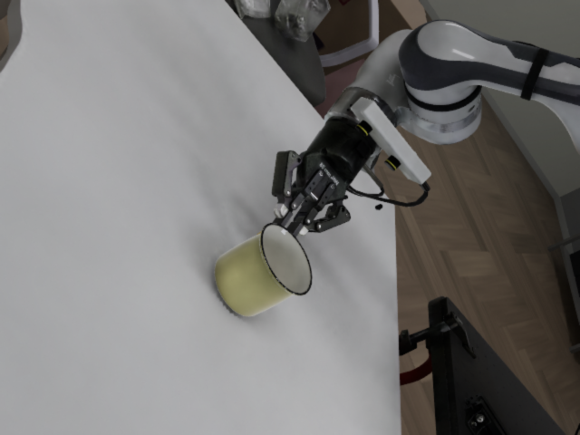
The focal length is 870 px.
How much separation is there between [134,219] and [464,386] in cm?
66.9

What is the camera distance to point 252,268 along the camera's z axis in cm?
102.9

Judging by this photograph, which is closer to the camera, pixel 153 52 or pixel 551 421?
pixel 153 52

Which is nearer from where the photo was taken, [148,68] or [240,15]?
[148,68]

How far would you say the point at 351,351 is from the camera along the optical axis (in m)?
1.29

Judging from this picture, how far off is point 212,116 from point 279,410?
44.2cm

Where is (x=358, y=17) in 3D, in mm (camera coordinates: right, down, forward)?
(228, -667, 2912)

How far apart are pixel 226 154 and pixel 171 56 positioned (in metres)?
0.16

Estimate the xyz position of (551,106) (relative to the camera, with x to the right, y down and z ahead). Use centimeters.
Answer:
(31.1, -13.2, 103.9)

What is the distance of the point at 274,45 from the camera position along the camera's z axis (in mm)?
2398

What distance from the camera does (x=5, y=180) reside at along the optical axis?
841 millimetres

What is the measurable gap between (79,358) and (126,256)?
15.9cm

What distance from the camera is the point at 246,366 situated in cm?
103.8

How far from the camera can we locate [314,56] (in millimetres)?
2594

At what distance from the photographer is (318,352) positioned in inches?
47.34

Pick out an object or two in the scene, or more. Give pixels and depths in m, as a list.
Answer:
- yellow mug (258,276): 1.026 m

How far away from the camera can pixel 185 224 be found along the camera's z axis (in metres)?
1.07

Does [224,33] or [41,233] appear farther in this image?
[224,33]
